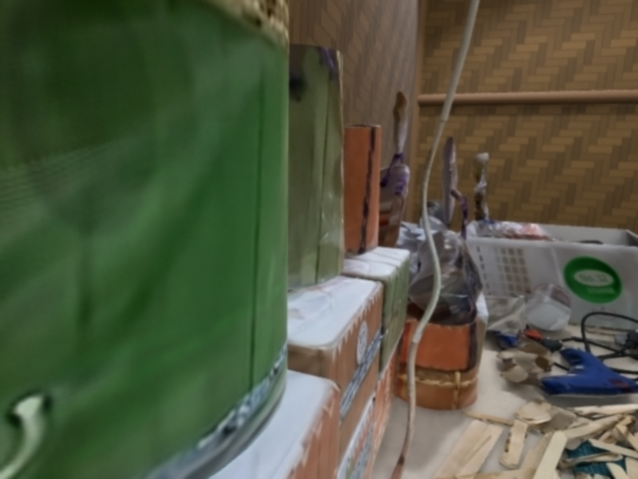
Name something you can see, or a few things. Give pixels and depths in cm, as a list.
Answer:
- off-white power cable [409, 433]: 33.8 cm
- blue glue gun [575, 382]: 48.3 cm

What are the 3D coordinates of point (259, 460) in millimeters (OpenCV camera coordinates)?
(-16, 58, 113)

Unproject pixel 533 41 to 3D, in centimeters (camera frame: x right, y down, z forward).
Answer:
(75.0, -69.1, 149.7)

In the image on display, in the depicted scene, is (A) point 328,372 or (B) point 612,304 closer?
(A) point 328,372

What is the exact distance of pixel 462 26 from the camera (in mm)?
1566

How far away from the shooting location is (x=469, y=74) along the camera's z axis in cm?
158.0

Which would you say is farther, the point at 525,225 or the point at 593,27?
the point at 593,27

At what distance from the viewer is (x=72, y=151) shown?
0.060 metres

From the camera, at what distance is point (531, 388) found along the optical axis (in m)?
0.517

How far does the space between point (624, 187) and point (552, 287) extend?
3.404 feet

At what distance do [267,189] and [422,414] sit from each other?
429 mm

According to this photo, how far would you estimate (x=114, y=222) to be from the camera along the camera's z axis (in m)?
0.065

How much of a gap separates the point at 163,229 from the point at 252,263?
2.3 centimetres

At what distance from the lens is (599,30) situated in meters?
1.429

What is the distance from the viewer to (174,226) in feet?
0.233

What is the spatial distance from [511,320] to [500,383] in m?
0.140

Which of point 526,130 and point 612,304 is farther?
point 526,130

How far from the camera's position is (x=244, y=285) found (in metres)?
0.086
